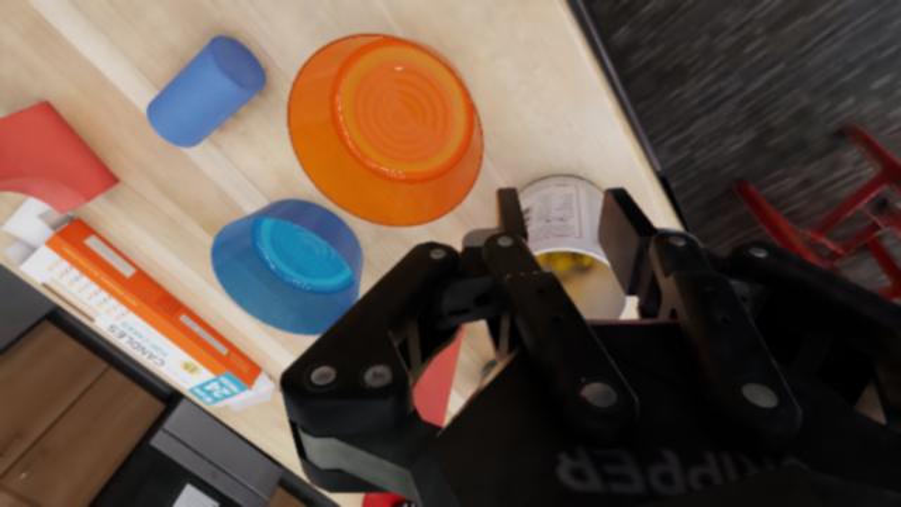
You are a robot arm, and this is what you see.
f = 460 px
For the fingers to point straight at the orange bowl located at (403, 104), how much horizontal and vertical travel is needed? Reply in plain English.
7.4 cm left and 0.1 cm up in the gripper's frame.

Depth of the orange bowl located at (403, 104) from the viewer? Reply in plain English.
The depth is 30.3 cm.

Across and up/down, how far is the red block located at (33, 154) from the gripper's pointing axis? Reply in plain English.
Aligning the claw with the red block located at (33, 154) in the tool frame takes 34.7 cm left and 3.8 cm down.

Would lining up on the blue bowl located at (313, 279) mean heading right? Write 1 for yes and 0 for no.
0

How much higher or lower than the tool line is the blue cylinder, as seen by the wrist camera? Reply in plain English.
1.1 cm up in the wrist view.

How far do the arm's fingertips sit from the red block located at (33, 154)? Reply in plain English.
That's about 38.6 cm.

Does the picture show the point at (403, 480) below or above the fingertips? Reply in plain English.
In the picture, the point at (403, 480) is below the fingertips.

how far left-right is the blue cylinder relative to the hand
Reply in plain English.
19.6 cm left to line up with the blue cylinder.

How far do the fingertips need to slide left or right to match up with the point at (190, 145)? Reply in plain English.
Approximately 22.5 cm left.

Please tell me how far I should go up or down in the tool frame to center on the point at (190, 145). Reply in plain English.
In the gripper's frame, the vertical correction needed to align with the point at (190, 145) is 2.9 cm down.

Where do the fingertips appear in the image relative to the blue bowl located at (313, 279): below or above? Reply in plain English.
The fingertips appear above the blue bowl located at (313, 279) in the image.

